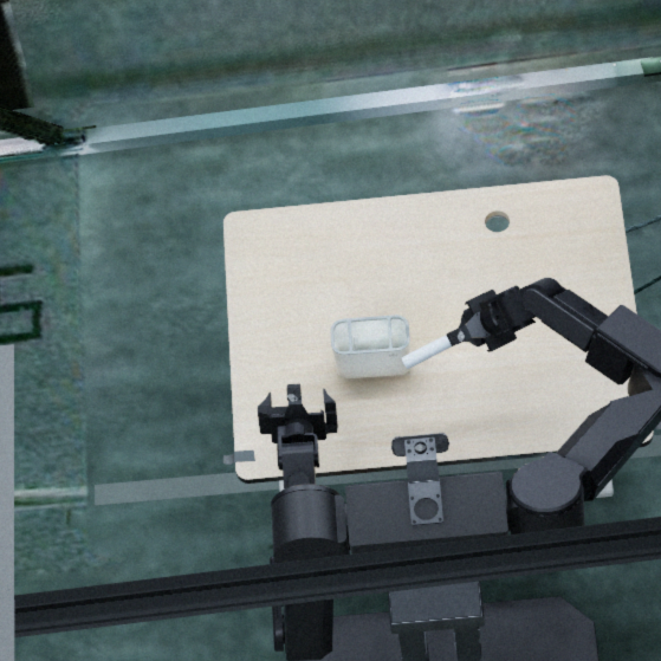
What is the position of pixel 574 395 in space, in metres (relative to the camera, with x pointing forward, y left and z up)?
(4.653, -0.468, -0.125)

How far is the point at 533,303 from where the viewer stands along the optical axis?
14.022 feet

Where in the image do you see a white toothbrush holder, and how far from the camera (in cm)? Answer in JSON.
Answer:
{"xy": [355, 354], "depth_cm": 461.0}

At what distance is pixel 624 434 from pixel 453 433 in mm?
615

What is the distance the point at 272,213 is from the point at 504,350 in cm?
56.6

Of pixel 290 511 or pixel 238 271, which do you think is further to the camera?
pixel 238 271

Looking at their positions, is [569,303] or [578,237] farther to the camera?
[578,237]

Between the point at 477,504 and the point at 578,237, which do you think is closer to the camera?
the point at 477,504

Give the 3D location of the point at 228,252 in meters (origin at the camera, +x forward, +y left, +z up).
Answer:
(4.868, 0.204, 0.157)

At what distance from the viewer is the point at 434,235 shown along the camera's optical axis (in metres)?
4.847

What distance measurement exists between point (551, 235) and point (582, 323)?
2.028 feet

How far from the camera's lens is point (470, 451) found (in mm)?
4615

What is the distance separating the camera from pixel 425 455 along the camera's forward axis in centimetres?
397.6

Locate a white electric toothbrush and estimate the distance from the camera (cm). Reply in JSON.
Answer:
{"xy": [428, 348], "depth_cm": 449.9}

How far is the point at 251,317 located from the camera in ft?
15.725

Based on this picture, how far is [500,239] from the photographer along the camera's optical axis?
4831mm

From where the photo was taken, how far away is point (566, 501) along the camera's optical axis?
12.938ft

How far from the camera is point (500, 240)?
15.845 feet

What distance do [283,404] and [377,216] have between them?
45.6 cm
